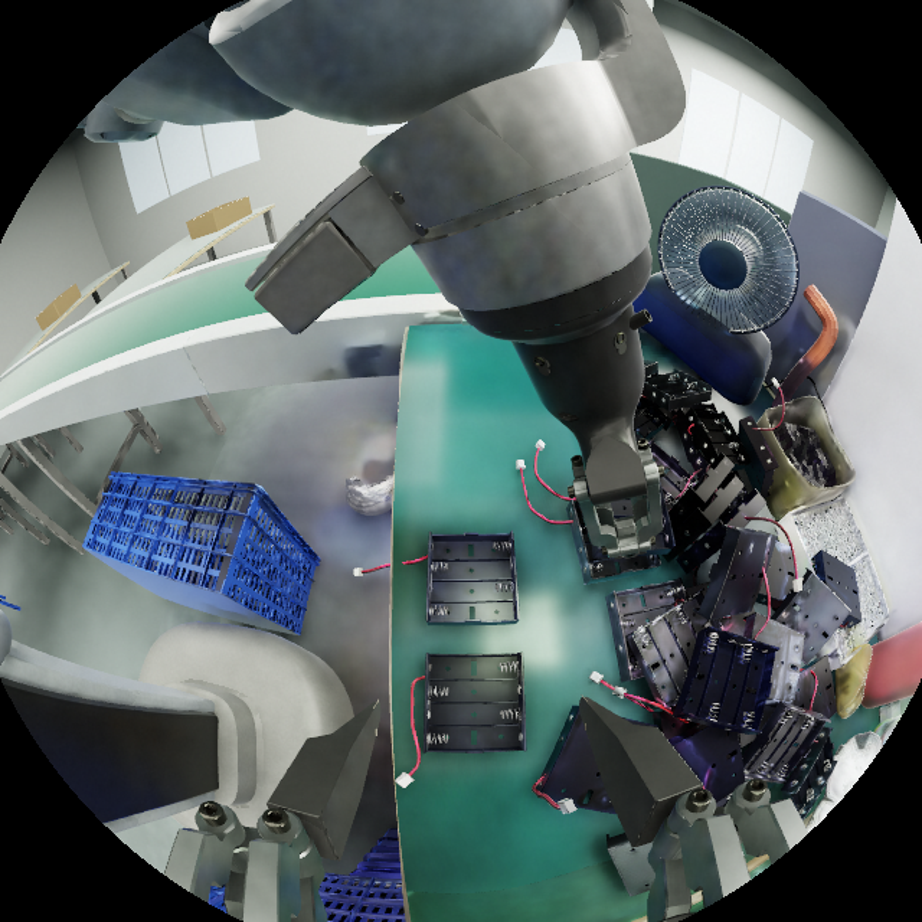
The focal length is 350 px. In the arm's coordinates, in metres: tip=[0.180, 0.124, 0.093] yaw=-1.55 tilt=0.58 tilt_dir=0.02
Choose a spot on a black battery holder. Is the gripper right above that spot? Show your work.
Black battery holder: at (451, 693)
Where the gripper would land: (471, 700)
Gap right in the picture: about -0.012 m
Gap up in the picture: about 0.005 m
Picture right, in the arm's axes = (cos(yaw), sin(yaw)) = (cos(-1.55), sin(-1.55)) = (0.021, -1.000)
Picture up, in the arm's axes = (-sin(yaw), cos(yaw)) = (1.000, 0.021)
Move = gap right * picture right + gap up * picture up = -0.012 * (0.021, -1.000) + 0.005 * (1.000, 0.021) = (0.005, 0.012) m
Target = tip + move = (0.180, 0.124) + (0.005, 0.012) = (0.185, 0.136) m
Length of the move = sqrt(0.005^2 + 0.012^2) = 0.013 m
Lined up (within 0.02 m)? 0.013 < 0.02, so yes
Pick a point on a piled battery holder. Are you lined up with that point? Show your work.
Piled battery holder: at (745, 510)
Where the gripper would land: (471, 700)
Gap right in the picture: about 0.193 m
Gap up in the picture: about 0.094 m
Picture right, in the arm's axes = (cos(yaw), sin(yaw)) = (cos(-1.55), sin(-1.55)) = (0.021, -1.000)
Picture up, in the arm's axes = (-sin(yaw), cos(yaw)) = (1.000, 0.021)
Move = gap right * picture right + gap up * picture up = 0.193 * (0.021, -1.000) + 0.094 * (1.000, 0.021) = (0.098, -0.191) m
Target = tip + move = (0.180, 0.124) + (0.098, -0.191) = (0.278, -0.067) m
Length of the move = sqrt(0.098^2 + (-0.191)^2) = 0.215 m
Lined up (within 0.02 m)? 0.215 >= 0.02, so no
